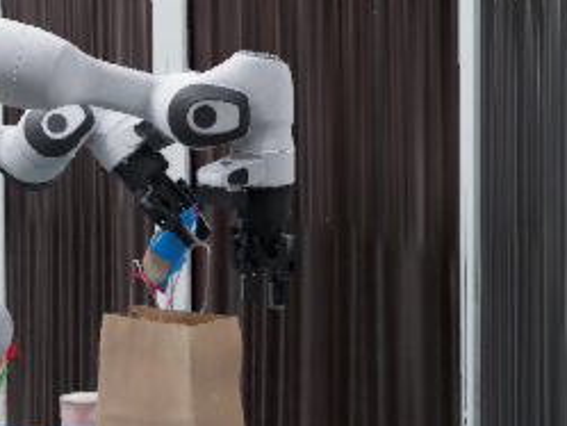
**Question:** Estimate the camera's range to pixel <21, 151>.
**Answer:** 4.32 m.

**Question:** How far away does the blue snack bag seen at <162, 254> sit from the point where this was shot?
**Answer:** 4.35 m.

**Question:** In this picture, how far from the camera is the brown paper bag seen at <183, 377>?
**Answer:** 4.36 m.

